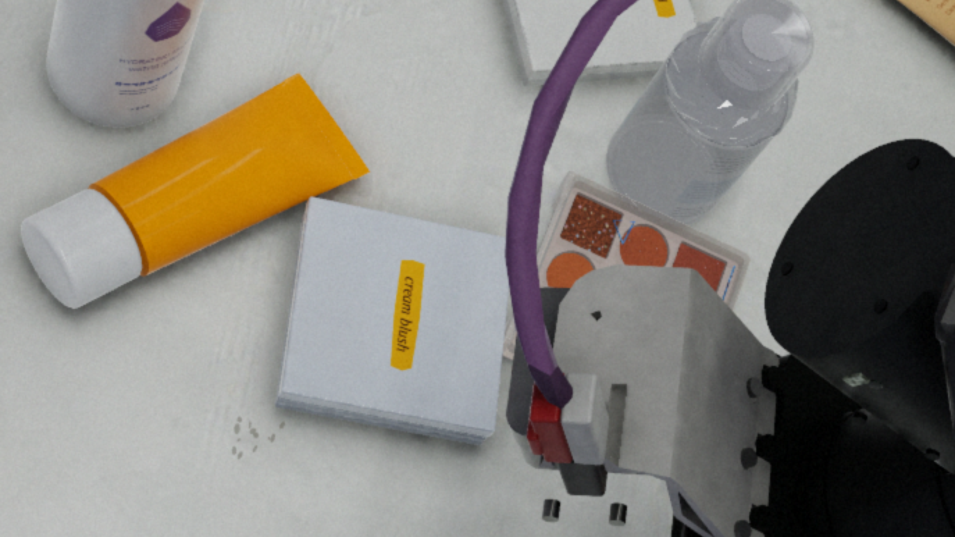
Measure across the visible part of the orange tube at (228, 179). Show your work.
Real size: about 3.8 cm
Endpoints: (200, 126), (253, 225)
Size in pixels = sqrt((253 - 200)^2 + (225 - 126)^2) = 112 px
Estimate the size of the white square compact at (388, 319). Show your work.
Real size: about 7.3 cm
Endpoints: (289, 301), (504, 341)
Size in pixels = sqrt((504 - 289)^2 + (341 - 301)^2) = 219 px
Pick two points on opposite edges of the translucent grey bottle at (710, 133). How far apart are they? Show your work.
Real size: about 4.4 cm
Endpoints: (645, 89), (752, 162)
Size in pixels = sqrt((752 - 645)^2 + (162 - 89)^2) = 130 px
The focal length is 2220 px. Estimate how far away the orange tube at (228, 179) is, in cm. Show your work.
Distance from the camera = focal length * real size / size in pixels = 2220 * 3.8 / 112 = 75.3 cm
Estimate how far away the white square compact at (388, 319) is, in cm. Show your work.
Distance from the camera = focal length * real size / size in pixels = 2220 * 7.3 / 219 = 74.0 cm
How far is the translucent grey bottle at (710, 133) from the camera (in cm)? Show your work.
Distance from the camera = focal length * real size / size in pixels = 2220 * 4.4 / 130 = 75.1 cm
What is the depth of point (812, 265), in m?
0.504
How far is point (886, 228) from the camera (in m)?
0.490
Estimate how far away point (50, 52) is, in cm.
73.3
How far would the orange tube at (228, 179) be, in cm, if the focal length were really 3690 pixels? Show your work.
Distance from the camera = focal length * real size / size in pixels = 3690 * 3.8 / 112 = 125.2 cm
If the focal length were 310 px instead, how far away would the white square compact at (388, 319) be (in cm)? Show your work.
Distance from the camera = focal length * real size / size in pixels = 310 * 7.3 / 219 = 10.3 cm
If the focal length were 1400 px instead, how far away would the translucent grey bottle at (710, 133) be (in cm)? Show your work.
Distance from the camera = focal length * real size / size in pixels = 1400 * 4.4 / 130 = 47.4 cm
